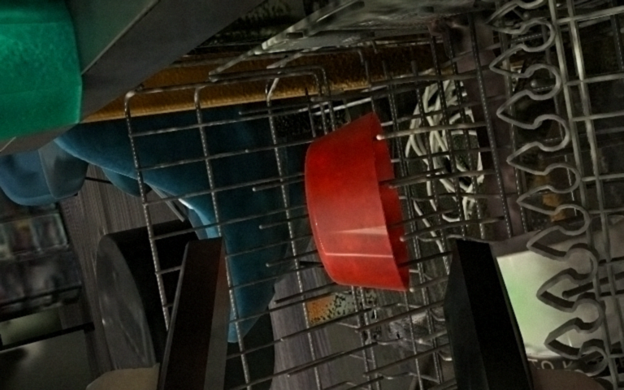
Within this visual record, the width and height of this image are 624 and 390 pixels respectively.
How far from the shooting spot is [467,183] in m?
1.38

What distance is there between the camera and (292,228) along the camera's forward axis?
2.267ft

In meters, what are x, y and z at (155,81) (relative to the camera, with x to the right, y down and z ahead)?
(-0.163, -0.118, 0.729)

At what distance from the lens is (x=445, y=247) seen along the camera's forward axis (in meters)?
0.50

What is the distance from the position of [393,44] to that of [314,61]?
0.10 meters

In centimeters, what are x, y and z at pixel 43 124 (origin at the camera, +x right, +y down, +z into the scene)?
(-12.0, -3.1, 31.2)

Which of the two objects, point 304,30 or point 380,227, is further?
point 304,30

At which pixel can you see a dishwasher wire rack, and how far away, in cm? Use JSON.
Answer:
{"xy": [345, 19], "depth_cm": 43.7}

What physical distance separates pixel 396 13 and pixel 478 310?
0.35m

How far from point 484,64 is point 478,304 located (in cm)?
38.1

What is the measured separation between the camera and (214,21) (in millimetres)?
247

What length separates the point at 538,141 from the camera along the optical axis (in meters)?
0.26

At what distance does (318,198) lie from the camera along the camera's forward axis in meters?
0.42

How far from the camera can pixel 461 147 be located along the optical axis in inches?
54.16

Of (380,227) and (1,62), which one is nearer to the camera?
(1,62)

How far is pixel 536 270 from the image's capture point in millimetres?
343

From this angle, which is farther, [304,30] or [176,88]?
[176,88]

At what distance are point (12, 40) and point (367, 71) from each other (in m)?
0.35
